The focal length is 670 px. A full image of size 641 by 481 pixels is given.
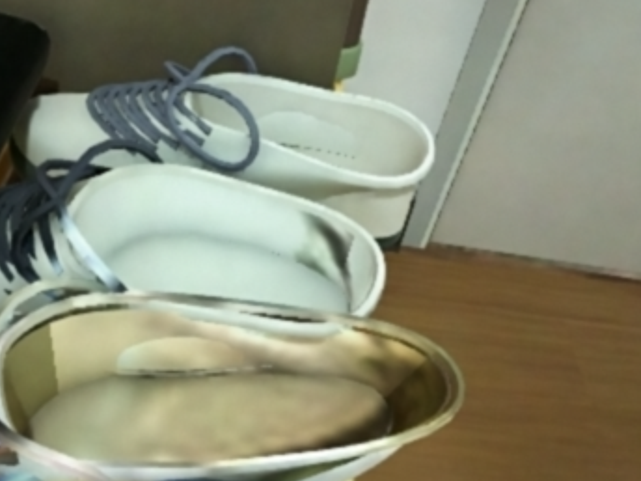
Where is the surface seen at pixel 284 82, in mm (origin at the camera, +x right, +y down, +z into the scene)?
(-20, -86, 370)

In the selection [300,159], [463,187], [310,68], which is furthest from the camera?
[463,187]

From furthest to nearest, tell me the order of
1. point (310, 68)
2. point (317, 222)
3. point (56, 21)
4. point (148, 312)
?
point (310, 68), point (56, 21), point (317, 222), point (148, 312)

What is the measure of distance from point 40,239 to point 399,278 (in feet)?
2.589

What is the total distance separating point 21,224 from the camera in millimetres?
250

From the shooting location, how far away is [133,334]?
25.4 centimetres

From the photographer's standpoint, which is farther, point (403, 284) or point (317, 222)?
point (403, 284)

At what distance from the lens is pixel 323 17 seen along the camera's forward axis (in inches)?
14.96

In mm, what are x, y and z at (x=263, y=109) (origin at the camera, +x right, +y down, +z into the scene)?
(-32, -73, 377)

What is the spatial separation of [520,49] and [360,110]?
0.530 metres

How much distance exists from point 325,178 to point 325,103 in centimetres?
6.7

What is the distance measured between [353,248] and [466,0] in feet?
1.925

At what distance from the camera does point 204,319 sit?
9.91 inches

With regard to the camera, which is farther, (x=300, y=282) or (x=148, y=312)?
(x=300, y=282)

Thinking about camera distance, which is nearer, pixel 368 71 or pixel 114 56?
pixel 114 56

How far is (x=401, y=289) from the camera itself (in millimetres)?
993

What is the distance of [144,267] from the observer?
31.3cm

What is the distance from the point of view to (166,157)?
325 mm

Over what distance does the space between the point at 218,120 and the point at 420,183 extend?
632mm

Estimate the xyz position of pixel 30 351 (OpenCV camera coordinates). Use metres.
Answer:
(-0.101, 0.039, 0.229)

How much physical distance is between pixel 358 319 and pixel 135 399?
0.095 meters

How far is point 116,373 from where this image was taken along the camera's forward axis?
0.875ft

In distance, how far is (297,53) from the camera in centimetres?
39.1
